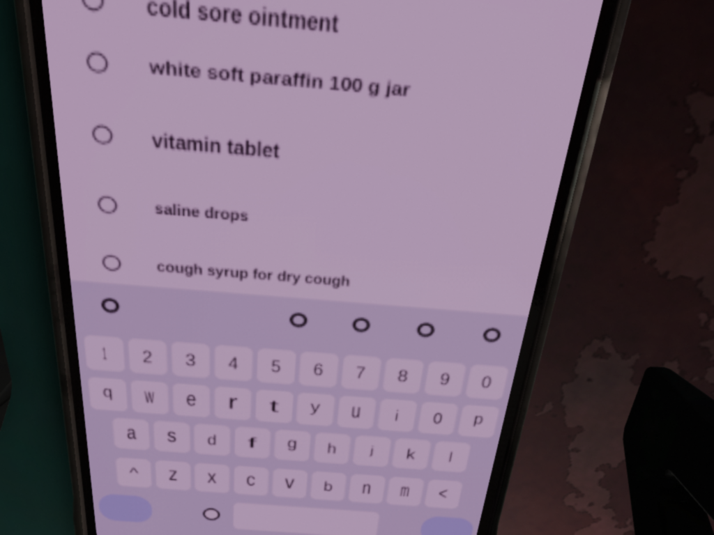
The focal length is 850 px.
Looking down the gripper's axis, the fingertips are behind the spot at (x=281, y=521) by 1 cm.
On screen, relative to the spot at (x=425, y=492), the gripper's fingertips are higher.
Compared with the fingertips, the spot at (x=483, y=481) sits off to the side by 3 cm right.
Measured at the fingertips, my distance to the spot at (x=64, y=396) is 5 cm.
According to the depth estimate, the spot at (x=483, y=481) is 15 cm from the camera.
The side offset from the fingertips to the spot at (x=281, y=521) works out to 1 cm left.
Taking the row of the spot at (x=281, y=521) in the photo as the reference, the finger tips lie above it.
